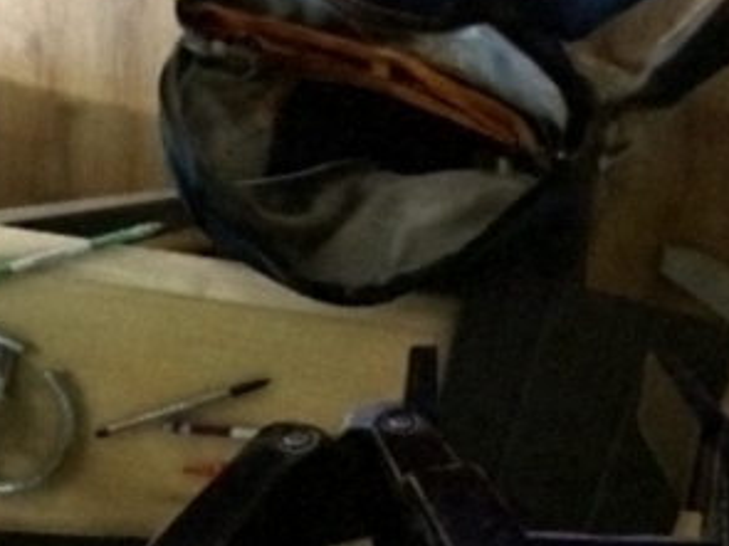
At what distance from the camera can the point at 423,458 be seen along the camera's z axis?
0.11 meters

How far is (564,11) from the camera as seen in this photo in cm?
33.1

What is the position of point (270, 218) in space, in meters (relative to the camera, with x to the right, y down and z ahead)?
(-0.053, -0.032, 0.413)

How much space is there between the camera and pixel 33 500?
553 millimetres

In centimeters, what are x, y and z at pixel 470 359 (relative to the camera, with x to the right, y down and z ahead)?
(7.8, 6.2, 44.9)

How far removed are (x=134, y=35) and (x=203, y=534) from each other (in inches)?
52.05

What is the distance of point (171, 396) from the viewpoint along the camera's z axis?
1.680 ft

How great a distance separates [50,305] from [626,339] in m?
0.42

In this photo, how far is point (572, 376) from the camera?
0.44 metres

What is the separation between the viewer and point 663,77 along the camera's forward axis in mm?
505

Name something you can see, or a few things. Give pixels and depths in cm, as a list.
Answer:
- paper towel holder (48, 475): 53.1 cm
- bag (364, 164): 46.8 cm

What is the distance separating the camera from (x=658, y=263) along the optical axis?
1.16 meters

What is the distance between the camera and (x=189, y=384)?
0.51 m
